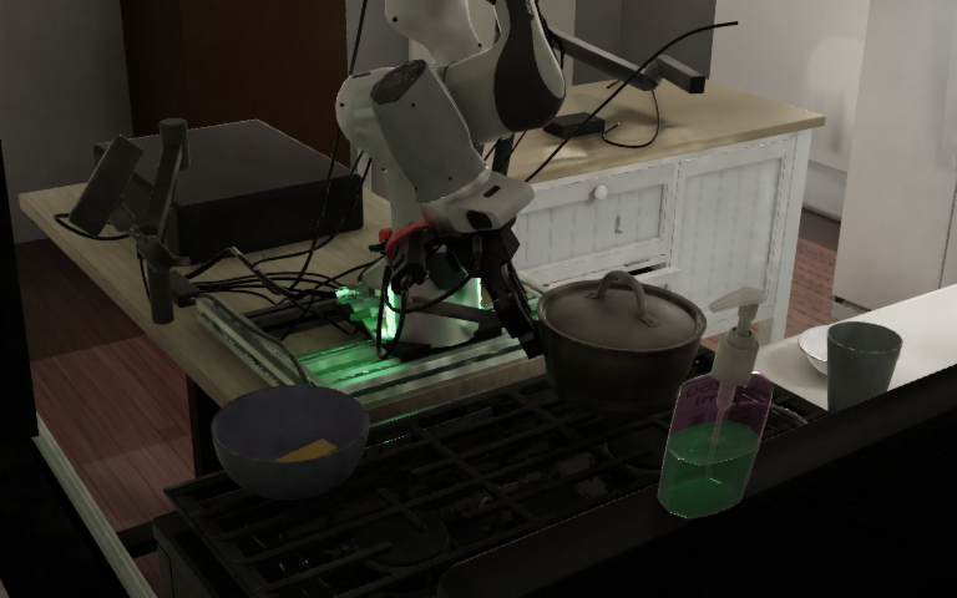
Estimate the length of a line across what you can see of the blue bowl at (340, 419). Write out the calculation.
Physical span ~ 16.0 cm
Edge pixels: (213, 442), (366, 442)
Apparent span = 366 - 213 = 153 px
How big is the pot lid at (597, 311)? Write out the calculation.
Physical span ~ 19.4 cm
Edge pixels: (537, 311), (702, 311)
Apparent span = 702 - 537 = 165 px
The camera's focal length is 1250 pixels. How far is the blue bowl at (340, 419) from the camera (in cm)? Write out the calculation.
Distance from the camera = focal length * physical span / apparent span = 1250 * 16.0 / 153 = 130.7 cm
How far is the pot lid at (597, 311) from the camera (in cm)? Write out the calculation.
Distance from the camera = focal length * physical span / apparent span = 1250 * 19.4 / 165 = 147.0 cm
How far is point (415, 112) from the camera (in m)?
1.296
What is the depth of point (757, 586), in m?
0.961
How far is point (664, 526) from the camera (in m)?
0.882
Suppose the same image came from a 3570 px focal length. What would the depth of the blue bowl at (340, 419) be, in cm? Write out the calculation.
Distance from the camera = focal length * physical span / apparent span = 3570 * 16.0 / 153 = 373.3 cm
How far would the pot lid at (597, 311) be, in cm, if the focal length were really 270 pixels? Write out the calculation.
Distance from the camera = focal length * physical span / apparent span = 270 * 19.4 / 165 = 31.7 cm
